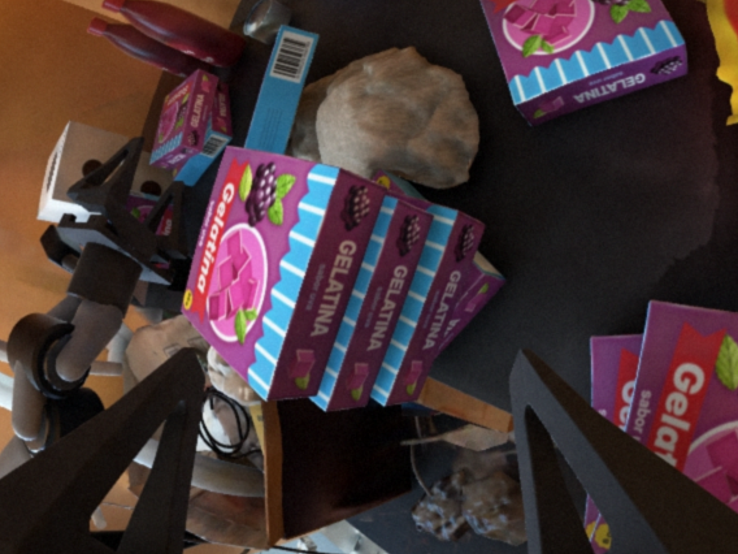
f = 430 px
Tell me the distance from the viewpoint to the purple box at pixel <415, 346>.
0.178 meters
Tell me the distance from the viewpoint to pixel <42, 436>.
0.236 meters
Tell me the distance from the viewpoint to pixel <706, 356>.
0.100 meters
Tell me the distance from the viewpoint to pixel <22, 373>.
0.231 meters
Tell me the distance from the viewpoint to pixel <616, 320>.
0.165 meters
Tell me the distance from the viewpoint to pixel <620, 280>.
0.166 meters
